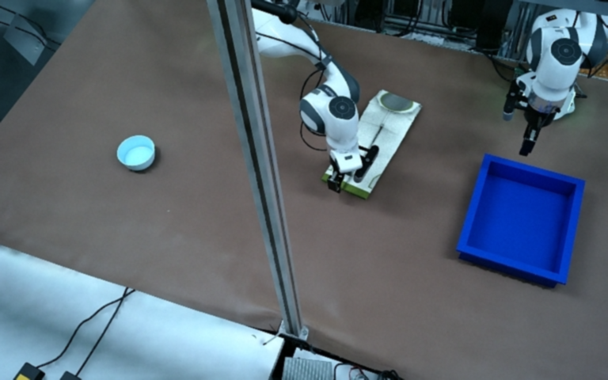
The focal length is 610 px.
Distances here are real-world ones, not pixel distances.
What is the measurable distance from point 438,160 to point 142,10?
130.0cm

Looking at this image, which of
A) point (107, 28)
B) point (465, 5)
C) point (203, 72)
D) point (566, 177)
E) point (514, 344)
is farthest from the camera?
point (465, 5)

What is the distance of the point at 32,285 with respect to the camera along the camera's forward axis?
1.768 metres

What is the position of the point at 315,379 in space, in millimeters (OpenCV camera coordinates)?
(28, 456, 1467)

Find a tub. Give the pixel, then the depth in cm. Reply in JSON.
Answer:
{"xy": [507, 209], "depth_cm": 181.0}

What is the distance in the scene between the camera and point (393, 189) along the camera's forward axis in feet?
6.145

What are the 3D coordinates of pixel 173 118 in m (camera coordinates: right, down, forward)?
(-0.443, -0.244, 2.077)

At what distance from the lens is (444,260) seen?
1736 millimetres

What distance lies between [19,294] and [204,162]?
668 mm

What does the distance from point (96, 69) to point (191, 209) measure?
73.7 centimetres

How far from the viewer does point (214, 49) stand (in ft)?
7.369

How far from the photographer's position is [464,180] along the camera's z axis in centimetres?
187.9

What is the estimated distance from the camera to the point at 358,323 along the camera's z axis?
5.405ft

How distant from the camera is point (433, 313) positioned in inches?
65.12

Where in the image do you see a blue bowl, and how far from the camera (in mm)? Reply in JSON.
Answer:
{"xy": [131, 150], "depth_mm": 2005}

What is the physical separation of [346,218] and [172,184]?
22.12 inches

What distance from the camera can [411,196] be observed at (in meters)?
1.856

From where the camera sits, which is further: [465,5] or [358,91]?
[465,5]

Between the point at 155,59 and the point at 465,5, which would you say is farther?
the point at 465,5
